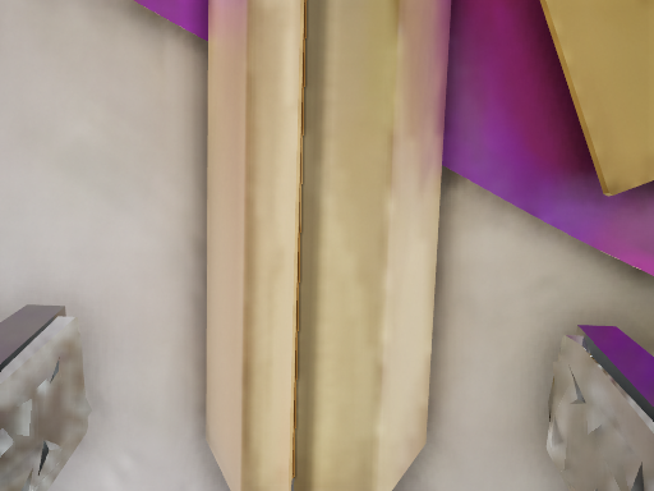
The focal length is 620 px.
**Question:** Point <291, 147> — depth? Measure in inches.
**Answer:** 2.7 inches

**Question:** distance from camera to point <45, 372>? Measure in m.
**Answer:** 0.061 metres

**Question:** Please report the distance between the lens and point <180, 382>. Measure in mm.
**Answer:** 94 millimetres

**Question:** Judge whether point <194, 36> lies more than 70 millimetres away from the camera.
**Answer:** yes

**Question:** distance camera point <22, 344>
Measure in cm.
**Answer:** 6.1 centimetres

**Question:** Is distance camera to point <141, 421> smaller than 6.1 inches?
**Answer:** yes

